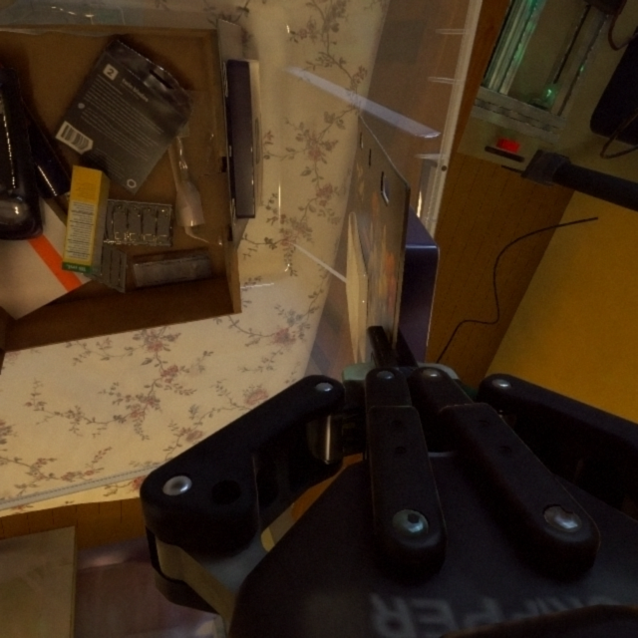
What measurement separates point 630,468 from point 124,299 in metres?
0.548

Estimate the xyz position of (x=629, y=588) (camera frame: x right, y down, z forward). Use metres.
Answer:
(0.049, 0.042, 0.069)

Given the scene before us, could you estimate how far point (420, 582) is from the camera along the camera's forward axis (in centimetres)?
6.9

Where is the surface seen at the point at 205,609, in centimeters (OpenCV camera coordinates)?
(-2.3, 5.8, 8.8)

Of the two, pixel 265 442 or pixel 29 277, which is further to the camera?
pixel 29 277

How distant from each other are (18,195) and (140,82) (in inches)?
6.34

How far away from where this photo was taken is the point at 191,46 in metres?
0.450

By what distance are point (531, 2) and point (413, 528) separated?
0.708 meters

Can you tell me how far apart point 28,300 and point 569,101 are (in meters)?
0.775

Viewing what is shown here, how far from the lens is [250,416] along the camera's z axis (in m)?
0.107

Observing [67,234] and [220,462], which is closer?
[220,462]

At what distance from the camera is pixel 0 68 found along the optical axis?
37.1 cm

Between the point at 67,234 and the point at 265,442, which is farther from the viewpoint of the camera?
the point at 67,234

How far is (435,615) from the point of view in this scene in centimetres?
6.5

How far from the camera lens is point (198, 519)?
0.080 metres

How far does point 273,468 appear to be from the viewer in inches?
4.21

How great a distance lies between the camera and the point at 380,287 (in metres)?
0.172

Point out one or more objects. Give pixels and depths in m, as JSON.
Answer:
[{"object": "grey rectangular case", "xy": [193, 263], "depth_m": 0.554}, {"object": "black flat box", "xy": [242, 142], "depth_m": 0.423}]
